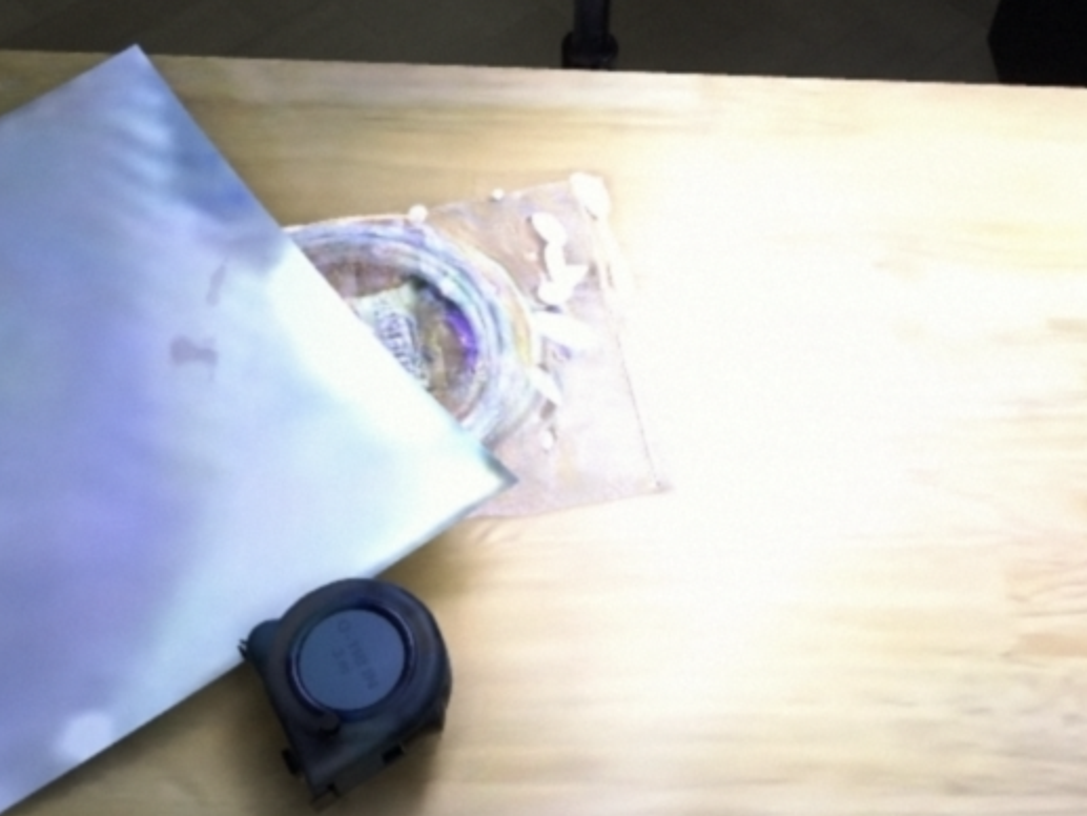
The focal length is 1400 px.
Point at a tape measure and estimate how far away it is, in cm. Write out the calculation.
Position in the image: (333, 650)
Endpoints: (301, 597), (402, 758)
Size in pixels = √((402 - 301)² + (758 - 597)²) = 190 px
True size ≈ 6.2 cm
Distance = focal length × true size / size in pixels = 1400 × 6.2 / 190 = 45.7 cm
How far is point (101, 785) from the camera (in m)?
0.461
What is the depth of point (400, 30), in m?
1.640
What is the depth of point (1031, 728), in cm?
48.4
